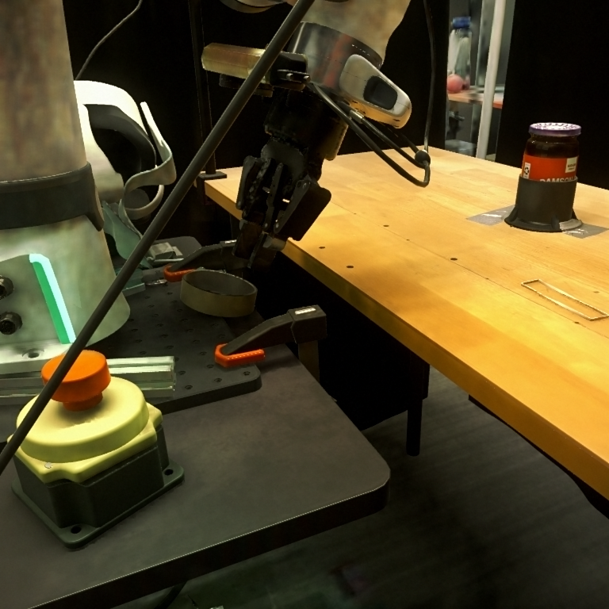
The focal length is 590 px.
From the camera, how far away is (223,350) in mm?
521

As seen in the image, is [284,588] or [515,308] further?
[284,588]

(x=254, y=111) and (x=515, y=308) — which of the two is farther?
(x=254, y=111)

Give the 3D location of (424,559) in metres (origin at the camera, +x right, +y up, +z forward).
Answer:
(0.280, -0.595, 1.372)

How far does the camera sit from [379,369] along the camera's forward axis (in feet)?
5.767

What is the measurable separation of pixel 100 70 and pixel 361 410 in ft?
3.799

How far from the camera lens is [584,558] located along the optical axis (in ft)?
4.467

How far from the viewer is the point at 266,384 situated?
514 millimetres

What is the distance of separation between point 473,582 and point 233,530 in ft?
3.748

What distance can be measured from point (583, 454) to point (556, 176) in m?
0.508

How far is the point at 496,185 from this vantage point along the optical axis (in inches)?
42.27

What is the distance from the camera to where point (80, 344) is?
0.225 m

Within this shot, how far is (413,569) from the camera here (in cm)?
134.6

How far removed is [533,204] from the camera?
82.7cm

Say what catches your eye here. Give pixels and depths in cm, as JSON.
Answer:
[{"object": "jar lid", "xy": [540, 128], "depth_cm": 79.9}, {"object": "dark jar", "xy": [538, 156], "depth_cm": 80.5}, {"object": "black holder", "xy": [548, 197], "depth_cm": 81.3}, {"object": "hollow ring", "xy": [214, 307], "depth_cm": 60.6}]

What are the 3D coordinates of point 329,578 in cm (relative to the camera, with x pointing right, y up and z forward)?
(5.7, -62.0, 133.1)

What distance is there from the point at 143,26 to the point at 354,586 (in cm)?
125.2

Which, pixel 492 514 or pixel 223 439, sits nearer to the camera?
pixel 223 439
